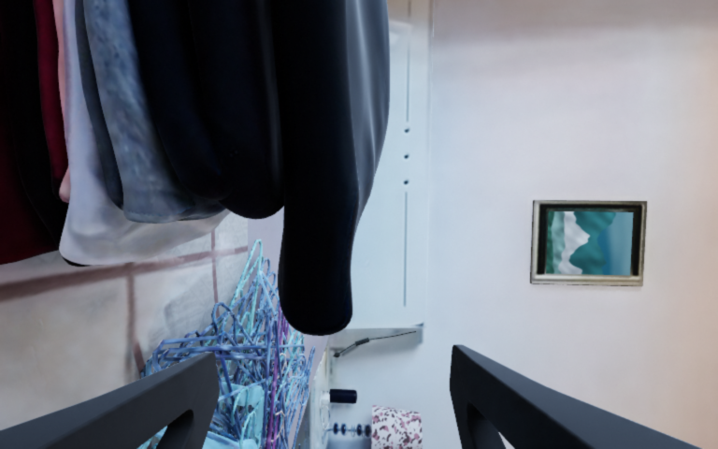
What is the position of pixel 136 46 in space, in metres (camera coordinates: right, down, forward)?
(-0.082, -0.066, 0.129)

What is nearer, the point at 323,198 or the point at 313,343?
the point at 323,198

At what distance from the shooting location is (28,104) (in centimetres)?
16.3

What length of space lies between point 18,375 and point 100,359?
0.238ft

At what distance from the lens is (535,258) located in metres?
1.806

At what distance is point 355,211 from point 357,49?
87 millimetres

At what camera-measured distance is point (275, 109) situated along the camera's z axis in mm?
147

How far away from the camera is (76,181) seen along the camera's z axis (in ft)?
0.486

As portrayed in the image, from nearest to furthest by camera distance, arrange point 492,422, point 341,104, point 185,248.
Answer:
1. point 492,422
2. point 341,104
3. point 185,248

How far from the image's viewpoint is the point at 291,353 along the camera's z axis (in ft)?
2.217

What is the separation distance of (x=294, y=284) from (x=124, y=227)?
0.284ft

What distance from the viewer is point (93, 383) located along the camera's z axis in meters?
0.286

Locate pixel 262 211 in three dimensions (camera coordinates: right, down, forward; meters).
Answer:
(-0.046, -0.006, 0.166)

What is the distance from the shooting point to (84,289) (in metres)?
0.280

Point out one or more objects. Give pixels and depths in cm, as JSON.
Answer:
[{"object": "blue-grey trousers", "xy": [112, 61], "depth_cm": 12.6}, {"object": "table lamp", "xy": [406, 422], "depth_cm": 169.4}, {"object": "dark trousers", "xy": [179, 109], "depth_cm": 12.7}, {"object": "black sweater", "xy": [353, 115], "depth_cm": 16.9}]

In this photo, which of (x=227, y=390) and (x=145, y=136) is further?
(x=227, y=390)

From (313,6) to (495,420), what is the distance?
15.2 cm

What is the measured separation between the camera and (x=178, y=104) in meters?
0.127
